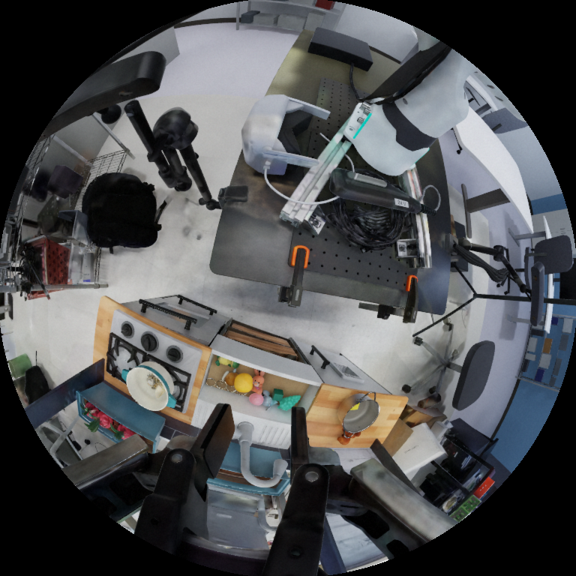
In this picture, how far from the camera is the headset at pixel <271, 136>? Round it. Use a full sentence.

Looking through the camera, the headset at pixel <271, 136> is about 27 cm away.

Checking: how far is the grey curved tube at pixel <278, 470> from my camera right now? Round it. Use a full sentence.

The camera sees the grey curved tube at pixel <278, 470> at a depth of 34 cm.

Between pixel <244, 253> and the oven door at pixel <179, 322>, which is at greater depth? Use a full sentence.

Checking pixel <244, 253> against the oven door at pixel <179, 322>, the farther from the camera turns out to be the oven door at pixel <179, 322>.

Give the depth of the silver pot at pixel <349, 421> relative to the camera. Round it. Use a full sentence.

From the viewpoint of this photo, the silver pot at pixel <349, 421> is 54 cm away.

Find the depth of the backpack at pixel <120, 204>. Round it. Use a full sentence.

From the viewpoint of this photo, the backpack at pixel <120, 204> is 76 cm away.

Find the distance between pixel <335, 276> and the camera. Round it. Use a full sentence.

The distance from the camera to pixel <335, 276> comes out to 38 cm.

